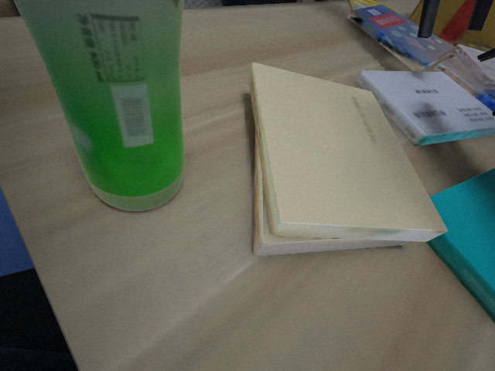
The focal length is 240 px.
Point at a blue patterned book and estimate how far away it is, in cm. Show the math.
Position in the image: (389, 22)
Edges: (351, 10), (438, 61)
Span in the image = sqrt((438 - 351)^2 + (61 - 10)^2) = 101 px
True span ≈ 20.8 cm
Depth = focal length * true span / span in the image = 240 * 20.8 / 101 = 49.4 cm
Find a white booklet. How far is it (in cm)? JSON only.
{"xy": [425, 115], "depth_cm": 32.1}
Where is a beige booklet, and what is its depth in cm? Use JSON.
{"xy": [313, 149], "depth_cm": 19.3}
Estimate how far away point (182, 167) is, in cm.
17.2
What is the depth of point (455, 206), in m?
0.23
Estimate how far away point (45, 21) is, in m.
0.08
